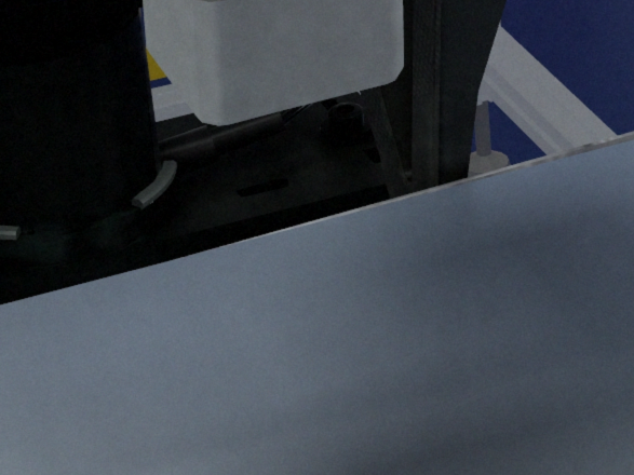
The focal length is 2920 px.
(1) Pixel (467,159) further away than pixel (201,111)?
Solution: Yes.
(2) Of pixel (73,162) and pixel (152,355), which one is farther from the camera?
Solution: Pixel (73,162).
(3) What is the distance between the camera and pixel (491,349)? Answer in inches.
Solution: 18.6 inches.
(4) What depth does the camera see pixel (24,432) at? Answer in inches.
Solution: 18.2 inches.
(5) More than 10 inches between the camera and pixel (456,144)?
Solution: Yes.
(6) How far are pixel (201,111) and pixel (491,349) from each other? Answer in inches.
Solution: 3.0 inches.
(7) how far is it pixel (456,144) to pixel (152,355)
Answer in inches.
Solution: 3.0 inches.
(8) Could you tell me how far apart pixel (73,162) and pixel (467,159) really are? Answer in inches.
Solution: 10.5 inches.
